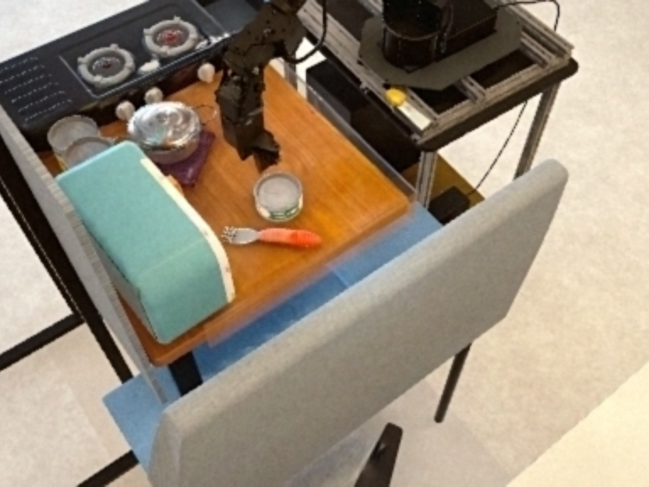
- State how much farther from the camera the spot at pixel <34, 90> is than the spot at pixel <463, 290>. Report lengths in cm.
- 14.2 centimeters
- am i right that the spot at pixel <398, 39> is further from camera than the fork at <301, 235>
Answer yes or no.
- Yes
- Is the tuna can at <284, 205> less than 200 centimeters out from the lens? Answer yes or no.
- Yes
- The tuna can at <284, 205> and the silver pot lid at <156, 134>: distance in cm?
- 20.9 centimeters
